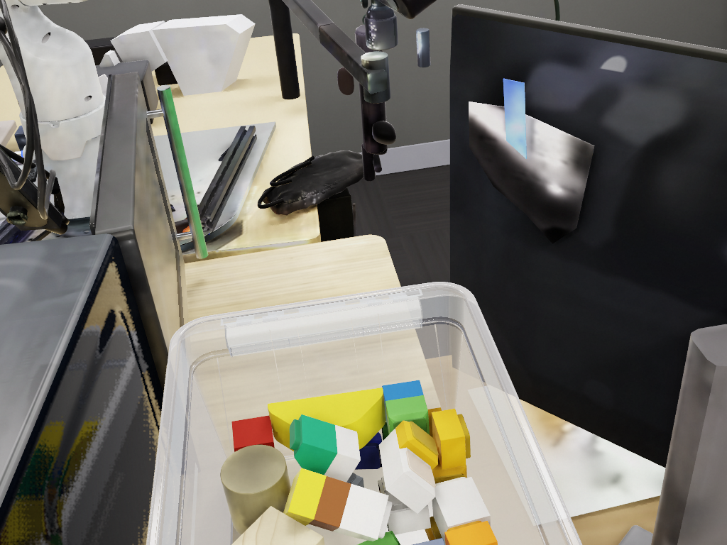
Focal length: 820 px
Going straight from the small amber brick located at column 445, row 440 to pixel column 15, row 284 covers 0.33 m.
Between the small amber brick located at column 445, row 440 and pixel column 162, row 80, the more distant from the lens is pixel column 162, row 80.
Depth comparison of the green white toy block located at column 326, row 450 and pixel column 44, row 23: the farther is pixel column 44, row 23.
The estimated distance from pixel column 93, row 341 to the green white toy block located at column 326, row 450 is 0.20 m.
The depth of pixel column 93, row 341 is 0.49 m.
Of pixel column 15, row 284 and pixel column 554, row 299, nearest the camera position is pixel column 15, row 284.
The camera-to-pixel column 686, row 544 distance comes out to 0.54 m.
